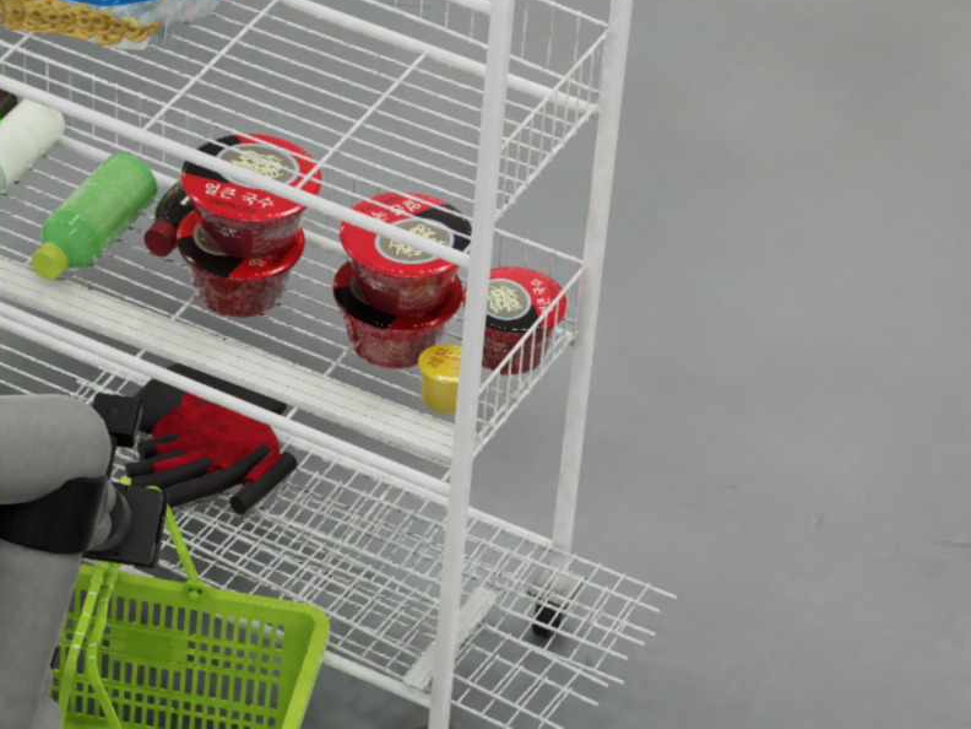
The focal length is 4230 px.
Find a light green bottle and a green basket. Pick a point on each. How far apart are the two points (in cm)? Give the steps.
Light green bottle: pixel (106, 203), depth ≈ 404.0 cm
Green basket: pixel (297, 676), depth ≈ 401.4 cm
Offset in the image plane ≈ 48.5 cm
Depth offset = 404.0 - 401.4 = 2.6 cm
Distance = √(offset in the image plane² + depth offset²) = √(48.5² + 2.6²) = 48.6 cm
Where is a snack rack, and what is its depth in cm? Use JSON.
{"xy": [467, 401], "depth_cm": 375.3}
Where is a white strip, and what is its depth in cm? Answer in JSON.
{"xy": [109, 311], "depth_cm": 399.5}
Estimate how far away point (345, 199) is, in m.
4.757
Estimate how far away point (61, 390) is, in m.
4.485
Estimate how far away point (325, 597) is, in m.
4.260
